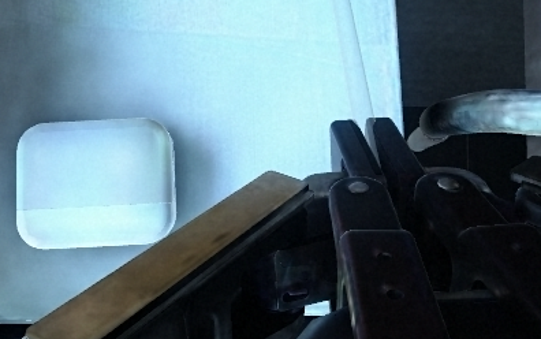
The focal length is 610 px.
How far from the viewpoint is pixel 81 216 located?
7.94 inches

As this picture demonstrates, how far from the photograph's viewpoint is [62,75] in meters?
0.227

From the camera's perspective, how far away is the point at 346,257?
98mm

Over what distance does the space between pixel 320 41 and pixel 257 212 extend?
0.447 ft

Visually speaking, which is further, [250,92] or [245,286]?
[250,92]

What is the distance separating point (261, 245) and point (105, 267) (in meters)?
0.127

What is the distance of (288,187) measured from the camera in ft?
0.390

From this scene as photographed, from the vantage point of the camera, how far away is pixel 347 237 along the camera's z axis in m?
0.102

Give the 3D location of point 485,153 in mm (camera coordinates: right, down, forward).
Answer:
(298, -23, 868)

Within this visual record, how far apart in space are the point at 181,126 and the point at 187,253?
13.3 centimetres

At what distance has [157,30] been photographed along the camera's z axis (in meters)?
0.230

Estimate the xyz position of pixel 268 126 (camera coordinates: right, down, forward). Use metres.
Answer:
(-0.001, -0.016, 0.229)

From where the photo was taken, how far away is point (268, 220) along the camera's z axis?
0.111 metres

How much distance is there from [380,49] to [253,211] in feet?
0.462

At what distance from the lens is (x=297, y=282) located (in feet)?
0.401

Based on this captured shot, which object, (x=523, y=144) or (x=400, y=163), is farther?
(x=523, y=144)

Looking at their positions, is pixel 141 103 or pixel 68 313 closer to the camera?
pixel 68 313
